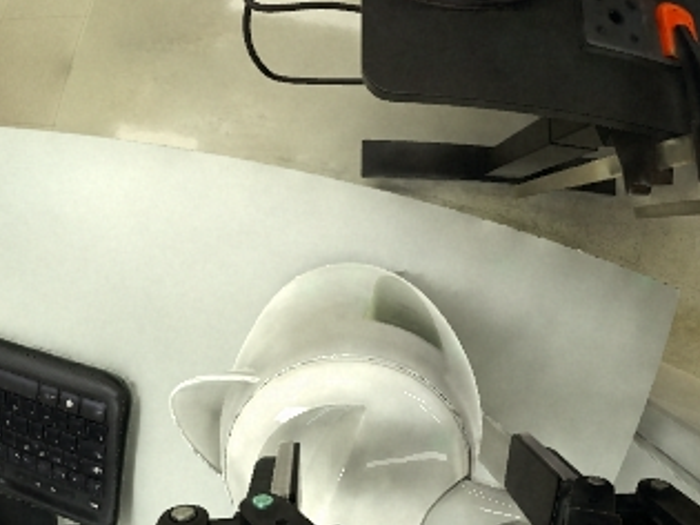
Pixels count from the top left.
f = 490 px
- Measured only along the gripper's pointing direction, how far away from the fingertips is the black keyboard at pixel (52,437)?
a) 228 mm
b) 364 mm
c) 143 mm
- a
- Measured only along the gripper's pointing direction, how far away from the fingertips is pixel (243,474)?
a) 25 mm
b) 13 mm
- a
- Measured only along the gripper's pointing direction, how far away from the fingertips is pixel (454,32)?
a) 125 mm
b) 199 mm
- a
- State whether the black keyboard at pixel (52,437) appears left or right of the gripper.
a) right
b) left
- b
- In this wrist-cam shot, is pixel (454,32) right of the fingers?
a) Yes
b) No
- a
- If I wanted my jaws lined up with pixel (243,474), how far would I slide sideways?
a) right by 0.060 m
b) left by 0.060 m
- b
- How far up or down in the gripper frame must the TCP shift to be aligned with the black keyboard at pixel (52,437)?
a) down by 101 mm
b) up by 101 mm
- a
